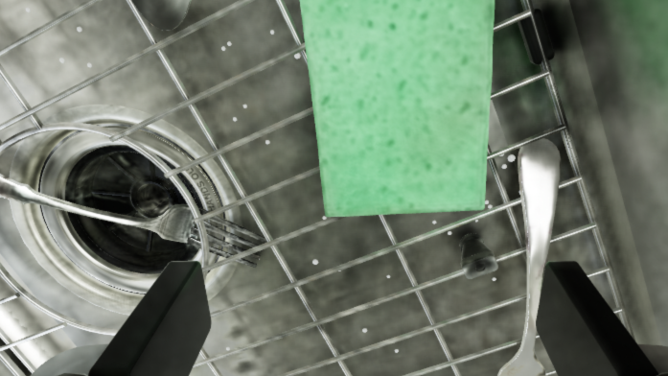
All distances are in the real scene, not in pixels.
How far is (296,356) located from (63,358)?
9.42 inches

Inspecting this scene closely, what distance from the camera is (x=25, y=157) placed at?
0.284 meters

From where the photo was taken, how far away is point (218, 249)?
287mm

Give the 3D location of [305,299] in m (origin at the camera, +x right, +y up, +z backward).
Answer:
(-0.015, -0.061, -0.257)

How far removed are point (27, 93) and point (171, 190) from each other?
0.306ft

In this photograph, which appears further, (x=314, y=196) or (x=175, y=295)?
(x=314, y=196)

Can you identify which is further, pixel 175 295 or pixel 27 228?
pixel 27 228

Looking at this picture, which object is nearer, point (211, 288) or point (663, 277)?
point (663, 277)

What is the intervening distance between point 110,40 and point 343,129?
0.452ft

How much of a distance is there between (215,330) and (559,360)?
0.255 metres

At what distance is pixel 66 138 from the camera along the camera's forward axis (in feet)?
0.930

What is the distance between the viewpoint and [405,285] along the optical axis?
11.11 inches

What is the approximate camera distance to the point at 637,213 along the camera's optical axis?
195 millimetres

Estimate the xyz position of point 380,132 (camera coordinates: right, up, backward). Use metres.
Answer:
(0.021, 0.024, -0.201)

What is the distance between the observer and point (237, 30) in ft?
0.785

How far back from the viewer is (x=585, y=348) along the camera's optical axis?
0.292 ft

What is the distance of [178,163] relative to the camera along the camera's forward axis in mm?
280
